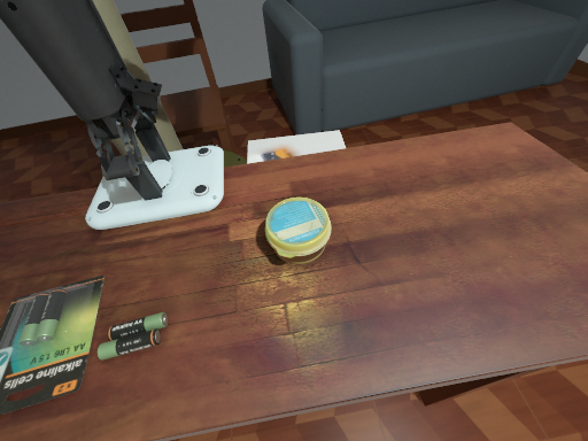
does the spot at pixel (193, 110) sit closer to the lens than the spot at pixel (238, 250) does
no
Pick the farther one: the spot at pixel (442, 98) or the spot at pixel (122, 98).
the spot at pixel (442, 98)
What distance separates the round tub located at (304, 258) from the camera in m?
0.280 m
Tell me the distance from the viewpoint to the spot at pixel (422, 37). (Unit: m)
1.650 m
How far apart, point to point, are the round tub located at (304, 258) and the spot at pixel (442, 98) in m?
2.004 m
